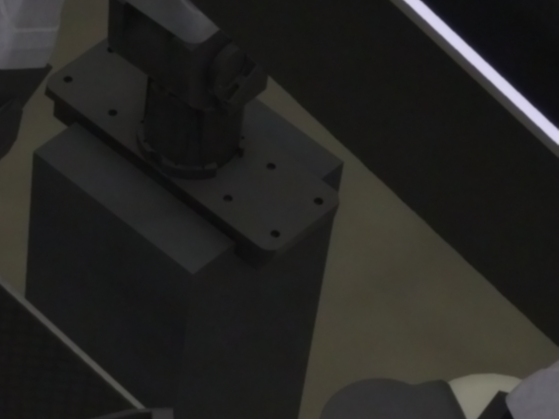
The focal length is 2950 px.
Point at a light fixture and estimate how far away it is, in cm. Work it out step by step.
Pixel: (348, 56)
Endpoints: (316, 119), (410, 19)
Size in the image = √((410 − 316)² + (119 − 19)²) = 137 px
Actual size ≈ 4.2 cm
Depth = focal length × actual size ÷ size in the image = 2950 × 4.2 ÷ 137 = 90.4 cm
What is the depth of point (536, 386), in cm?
141.6
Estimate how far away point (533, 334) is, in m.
2.770
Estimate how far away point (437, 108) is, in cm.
88.7
